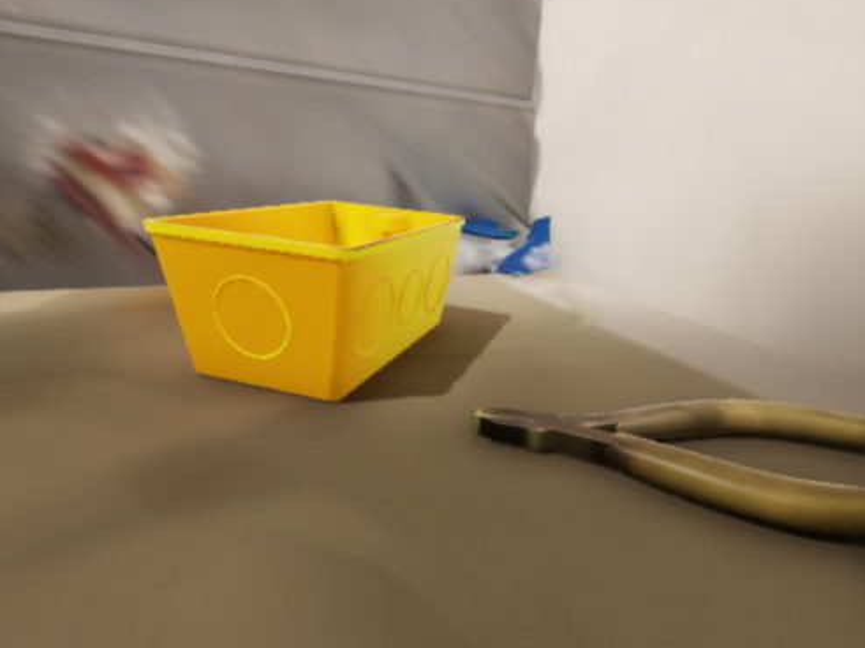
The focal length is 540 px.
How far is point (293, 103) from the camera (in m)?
0.316
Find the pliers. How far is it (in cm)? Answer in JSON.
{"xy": [679, 471], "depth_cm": 12.7}
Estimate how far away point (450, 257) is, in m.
0.227
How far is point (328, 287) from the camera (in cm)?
14.3
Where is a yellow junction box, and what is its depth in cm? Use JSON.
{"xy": [372, 301], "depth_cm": 16.2}
